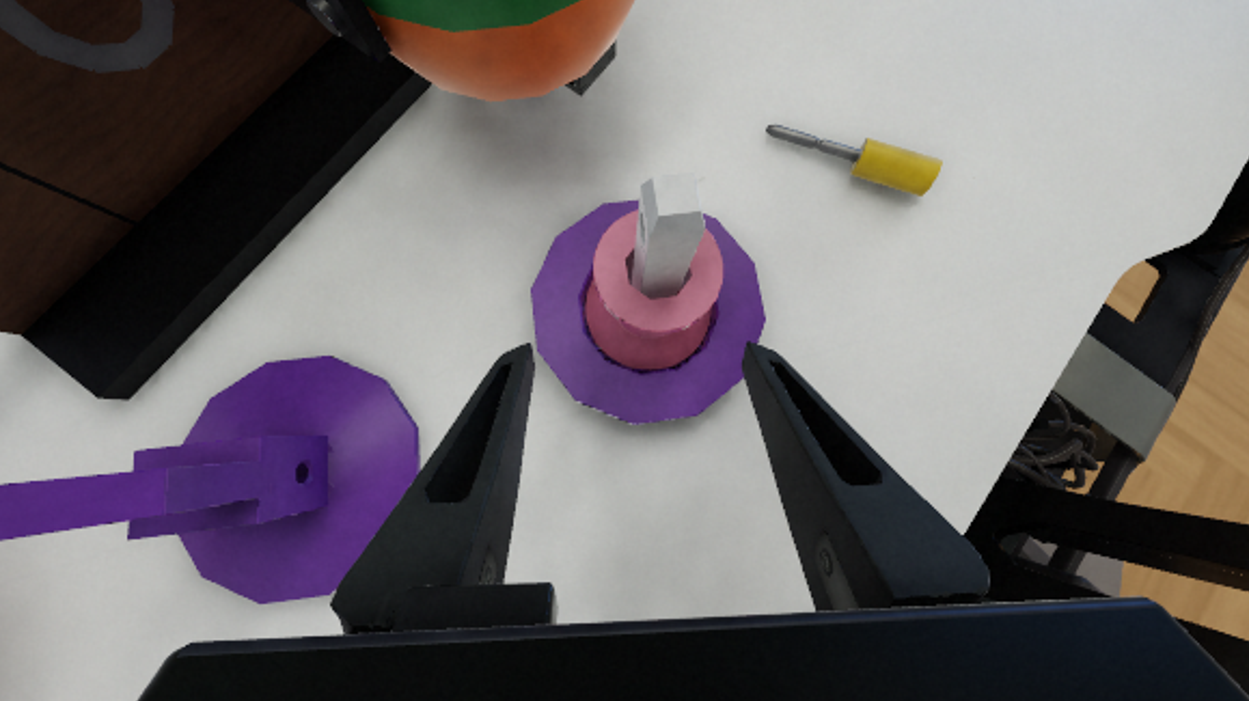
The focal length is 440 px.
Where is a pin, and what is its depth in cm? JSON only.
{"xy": [868, 158], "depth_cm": 21.0}
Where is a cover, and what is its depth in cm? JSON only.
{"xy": [283, 527], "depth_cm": 17.1}
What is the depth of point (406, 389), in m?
0.20
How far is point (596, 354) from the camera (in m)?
0.18
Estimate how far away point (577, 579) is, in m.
0.19
